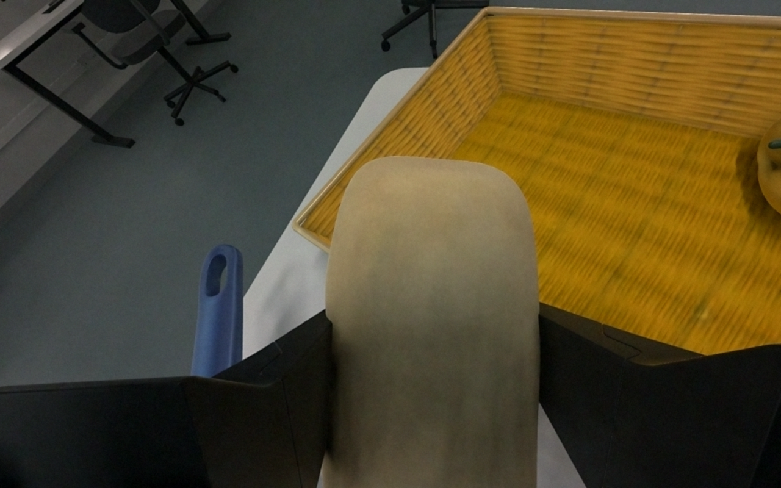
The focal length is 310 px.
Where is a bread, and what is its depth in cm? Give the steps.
Pixel: (402, 292)
Edge pixels: (331, 321), (538, 326)
Size in the image = √((538 - 331)² + (326 - 321)²) = 207 px
Real size ≈ 5.4 cm
Distance from the camera = focal length × real size / size in the image = 310 × 5.4 / 207 = 8.1 cm
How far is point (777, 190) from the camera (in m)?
0.184
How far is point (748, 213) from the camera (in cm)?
20.2
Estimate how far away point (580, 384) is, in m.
0.069
